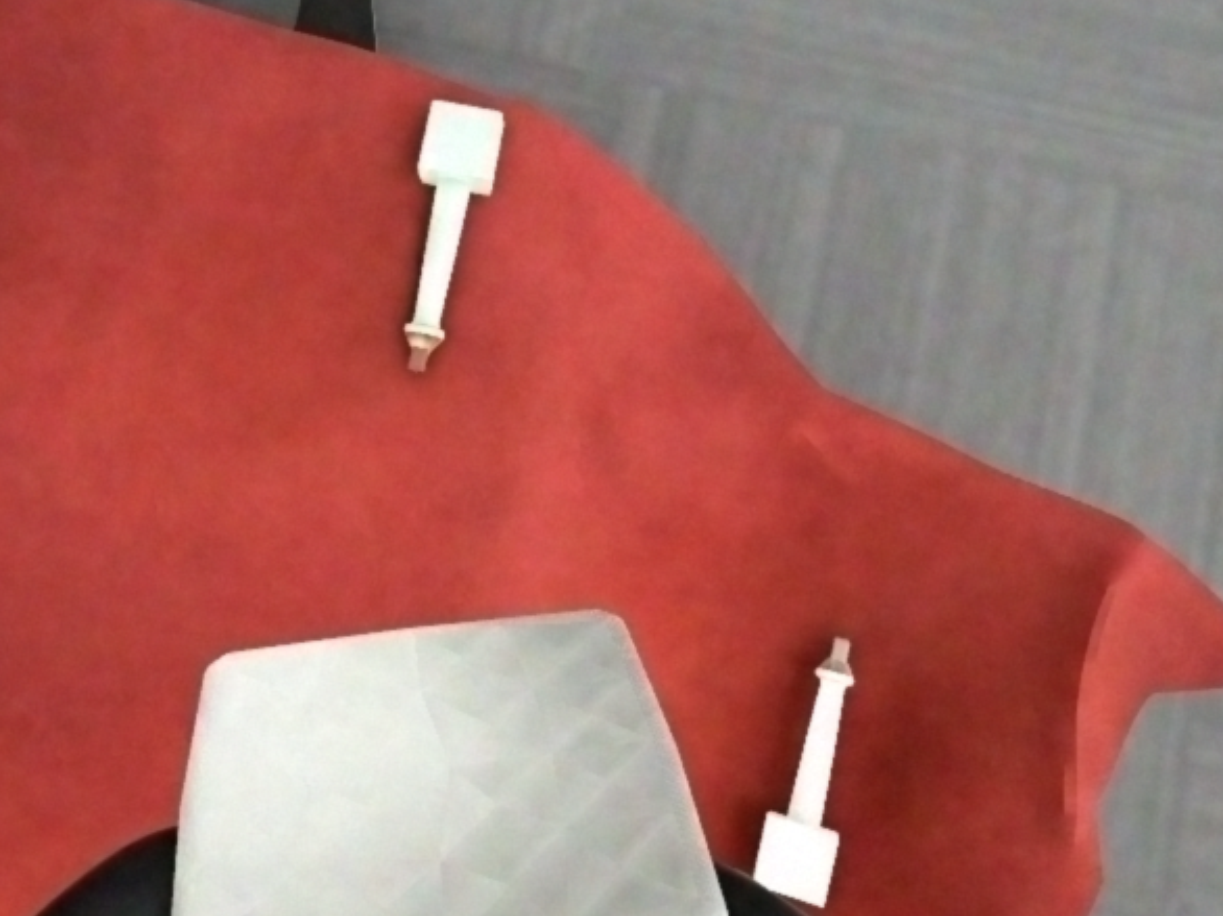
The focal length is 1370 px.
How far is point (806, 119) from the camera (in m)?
1.068
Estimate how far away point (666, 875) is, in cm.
10.2
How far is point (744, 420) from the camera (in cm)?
83.0
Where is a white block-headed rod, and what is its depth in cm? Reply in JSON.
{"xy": [810, 854], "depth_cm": 80.3}
